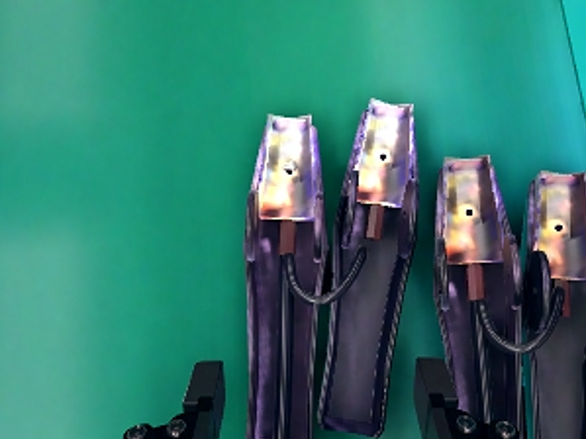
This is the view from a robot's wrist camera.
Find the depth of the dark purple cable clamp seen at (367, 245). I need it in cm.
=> around 21.4 centimetres
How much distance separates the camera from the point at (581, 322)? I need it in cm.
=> around 20.4 centimetres
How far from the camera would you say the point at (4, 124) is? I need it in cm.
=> around 23.1 centimetres
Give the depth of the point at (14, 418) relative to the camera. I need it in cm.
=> around 21.3 centimetres
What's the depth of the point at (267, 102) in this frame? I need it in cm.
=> around 22.8 centimetres
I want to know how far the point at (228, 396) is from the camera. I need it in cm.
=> around 21.1 centimetres
